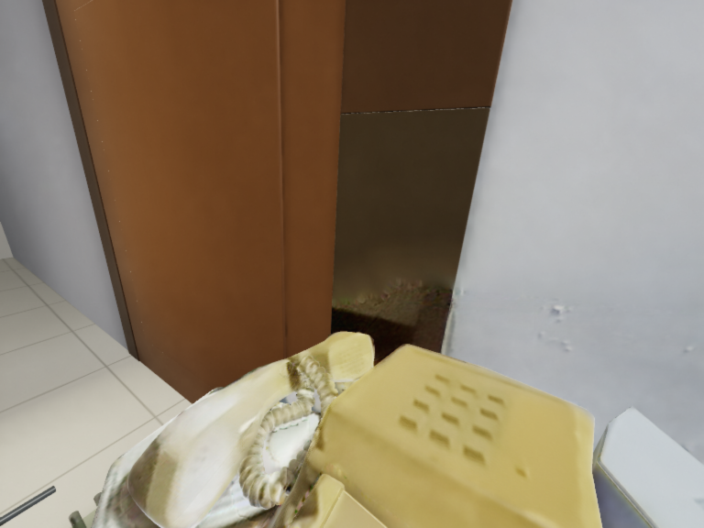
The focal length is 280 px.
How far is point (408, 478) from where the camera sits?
11.6 centimetres

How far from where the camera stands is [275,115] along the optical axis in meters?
0.342

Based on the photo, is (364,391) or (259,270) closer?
(364,391)

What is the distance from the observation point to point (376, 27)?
25.8 cm

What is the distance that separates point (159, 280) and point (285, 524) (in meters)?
0.664

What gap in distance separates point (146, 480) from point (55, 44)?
948mm

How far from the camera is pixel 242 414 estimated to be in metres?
0.184

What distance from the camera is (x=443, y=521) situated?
0.352 ft

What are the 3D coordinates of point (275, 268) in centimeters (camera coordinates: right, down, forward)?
(-11.5, 0.6, 41.4)

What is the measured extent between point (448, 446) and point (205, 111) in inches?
19.44

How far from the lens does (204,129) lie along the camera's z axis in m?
0.420

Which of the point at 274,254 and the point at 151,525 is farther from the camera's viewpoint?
the point at 274,254

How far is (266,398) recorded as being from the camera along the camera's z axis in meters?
0.207

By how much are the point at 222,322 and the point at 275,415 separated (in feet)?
1.252

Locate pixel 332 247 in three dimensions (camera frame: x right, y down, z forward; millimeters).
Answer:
(-25, -21, 353)

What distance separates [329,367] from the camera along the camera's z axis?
245mm

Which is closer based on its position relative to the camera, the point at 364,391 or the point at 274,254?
the point at 364,391
